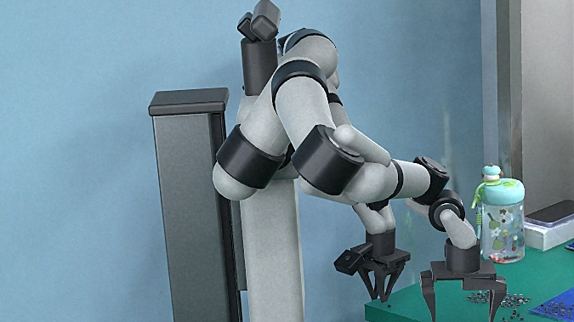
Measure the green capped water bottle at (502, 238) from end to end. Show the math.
Real span ≈ 12.4 cm
Edge pixels: (502, 206), (503, 264)
Span in pixels = √((503 - 502)² + (264 - 206)²) = 58 px
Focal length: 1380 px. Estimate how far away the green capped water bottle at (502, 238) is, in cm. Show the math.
Depth = focal length · real span / span in pixels = 1380 · 12.4 / 58 = 295.0 cm
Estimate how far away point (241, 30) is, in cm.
225.0
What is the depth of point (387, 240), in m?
2.575
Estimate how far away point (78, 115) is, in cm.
252.0
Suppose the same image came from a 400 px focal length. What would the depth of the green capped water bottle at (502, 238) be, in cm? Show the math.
Depth = focal length · real span / span in pixels = 400 · 12.4 / 58 = 85.5 cm
